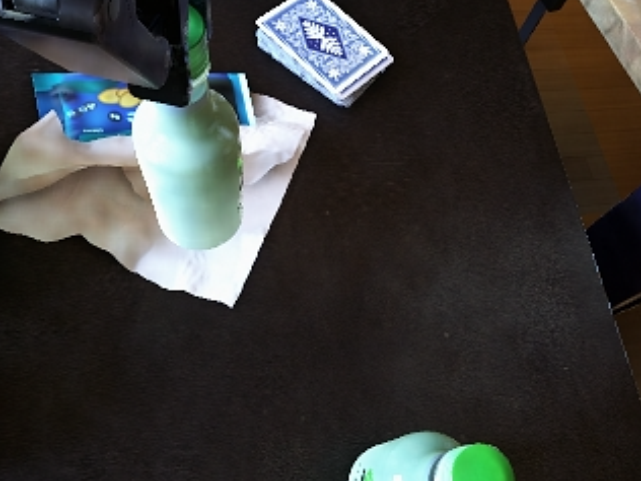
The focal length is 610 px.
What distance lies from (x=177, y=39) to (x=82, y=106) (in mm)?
268

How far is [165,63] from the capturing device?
175 mm

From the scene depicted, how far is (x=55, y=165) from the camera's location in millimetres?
392

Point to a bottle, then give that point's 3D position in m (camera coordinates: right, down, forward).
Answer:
(181, 175), at (-0.060, -0.029, 0.272)

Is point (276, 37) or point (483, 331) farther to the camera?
point (276, 37)

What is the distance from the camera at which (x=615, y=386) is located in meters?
0.414

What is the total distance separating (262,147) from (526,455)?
268 mm

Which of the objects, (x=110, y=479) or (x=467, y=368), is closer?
(x=110, y=479)

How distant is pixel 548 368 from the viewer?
0.414 m

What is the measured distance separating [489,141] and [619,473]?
0.258 metres

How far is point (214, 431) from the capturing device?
0.373 m

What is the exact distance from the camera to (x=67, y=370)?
377 mm

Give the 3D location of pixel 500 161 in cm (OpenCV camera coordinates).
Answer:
(14.4, -6.3, 47.4)

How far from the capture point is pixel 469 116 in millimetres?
487

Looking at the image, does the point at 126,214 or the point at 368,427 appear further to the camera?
the point at 126,214

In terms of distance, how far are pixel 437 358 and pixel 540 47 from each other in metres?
1.332

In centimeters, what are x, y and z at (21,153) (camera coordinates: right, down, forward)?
(-18.5, -5.5, 39.4)

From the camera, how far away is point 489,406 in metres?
0.399
